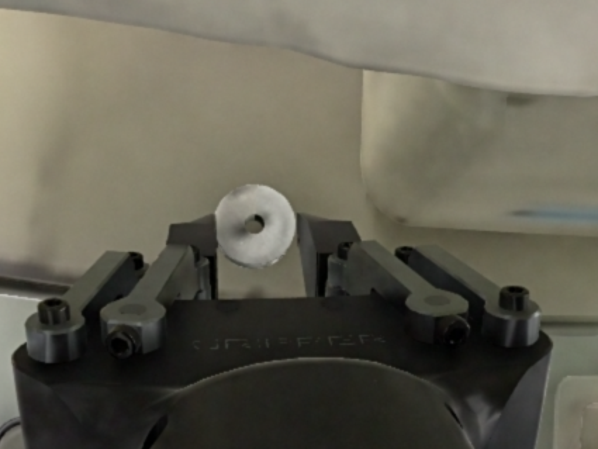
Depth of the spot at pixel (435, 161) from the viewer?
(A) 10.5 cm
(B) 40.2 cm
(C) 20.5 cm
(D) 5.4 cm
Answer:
C
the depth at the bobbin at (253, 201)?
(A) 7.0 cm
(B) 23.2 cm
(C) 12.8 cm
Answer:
B
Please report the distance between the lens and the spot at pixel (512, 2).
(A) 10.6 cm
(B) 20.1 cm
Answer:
A
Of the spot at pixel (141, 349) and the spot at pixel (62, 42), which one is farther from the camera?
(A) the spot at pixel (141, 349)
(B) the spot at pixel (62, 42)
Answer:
B
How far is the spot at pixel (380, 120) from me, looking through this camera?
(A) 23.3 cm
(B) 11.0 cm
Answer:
A
